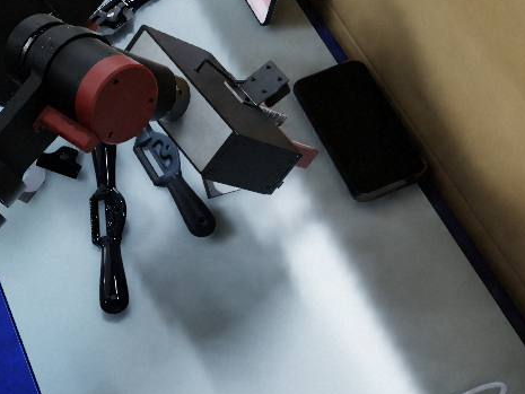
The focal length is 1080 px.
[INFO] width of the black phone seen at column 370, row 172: 7.7 centimeters
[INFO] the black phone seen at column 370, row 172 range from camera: 97.7 centimeters
